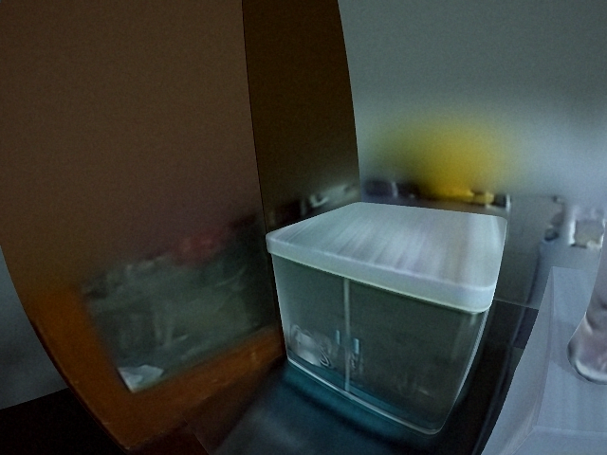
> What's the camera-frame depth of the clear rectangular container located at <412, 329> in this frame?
The camera is 26.4 centimeters from the clear rectangular container located at <412, 329>.
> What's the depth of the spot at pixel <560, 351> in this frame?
The camera is 13.7 centimeters from the spot at pixel <560, 351>.
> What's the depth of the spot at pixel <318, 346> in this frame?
The camera is 40.0 centimeters from the spot at pixel <318, 346>.
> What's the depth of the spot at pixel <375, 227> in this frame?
The camera is 39.6 centimeters from the spot at pixel <375, 227>.
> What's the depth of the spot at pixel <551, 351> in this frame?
The camera is 14.2 centimeters from the spot at pixel <551, 351>.
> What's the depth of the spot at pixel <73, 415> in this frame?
The camera is 87.8 centimeters from the spot at pixel <73, 415>.
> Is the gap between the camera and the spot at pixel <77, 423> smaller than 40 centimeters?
No.
